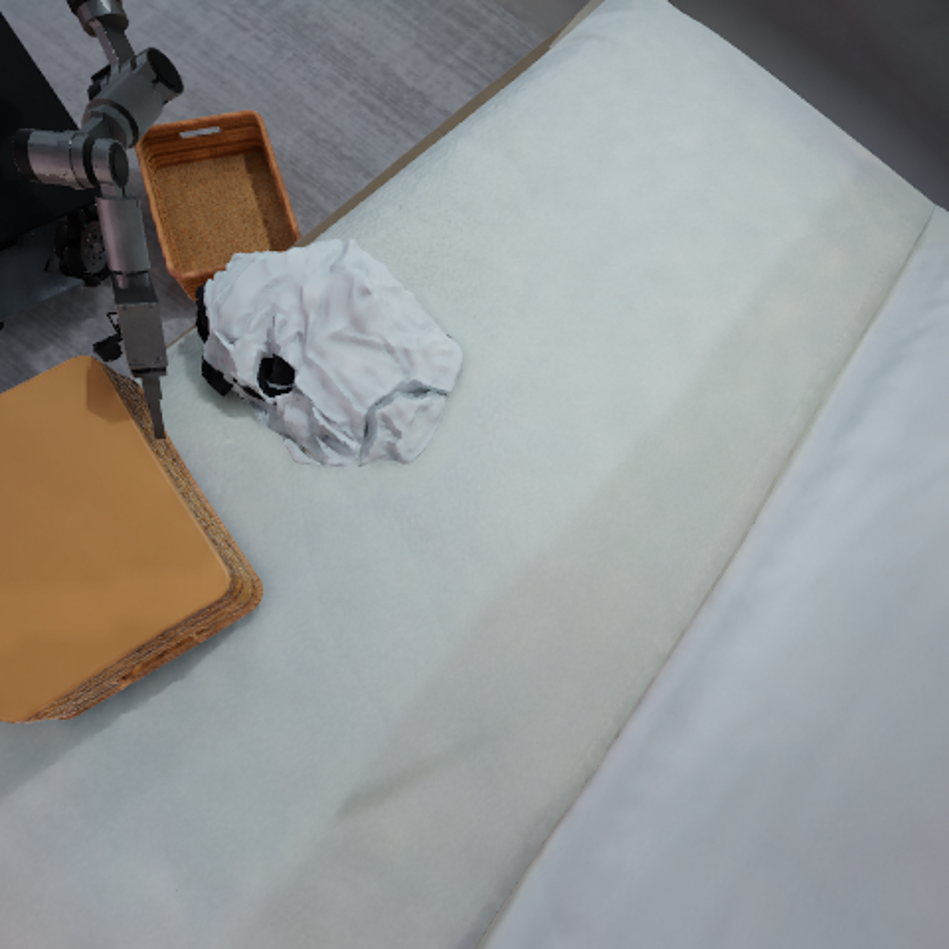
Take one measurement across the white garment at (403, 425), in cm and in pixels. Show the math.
True size ≈ 11.4 cm
Edges: (397, 461), (409, 391)
Size in pixels = √((409 − 397)² + (461 − 391)²) = 71 px
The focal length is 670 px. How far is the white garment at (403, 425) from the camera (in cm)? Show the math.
Distance from the camera = focal length × true size ÷ size in pixels = 670 × 11.4 ÷ 71 = 107.6 cm
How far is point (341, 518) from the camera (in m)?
0.988
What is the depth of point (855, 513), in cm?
106.5
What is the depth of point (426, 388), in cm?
105.7
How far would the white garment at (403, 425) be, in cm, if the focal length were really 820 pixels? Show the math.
Distance from the camera = focal length × true size ÷ size in pixels = 820 × 11.4 ÷ 71 = 131.7 cm
